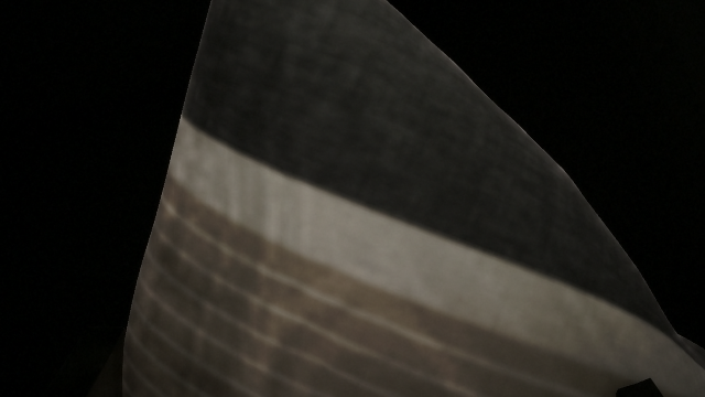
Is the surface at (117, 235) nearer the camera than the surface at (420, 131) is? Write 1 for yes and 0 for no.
0
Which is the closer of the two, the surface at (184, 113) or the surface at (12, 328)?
the surface at (184, 113)
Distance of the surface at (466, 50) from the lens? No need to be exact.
54 cm
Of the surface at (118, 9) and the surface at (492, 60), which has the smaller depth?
the surface at (118, 9)
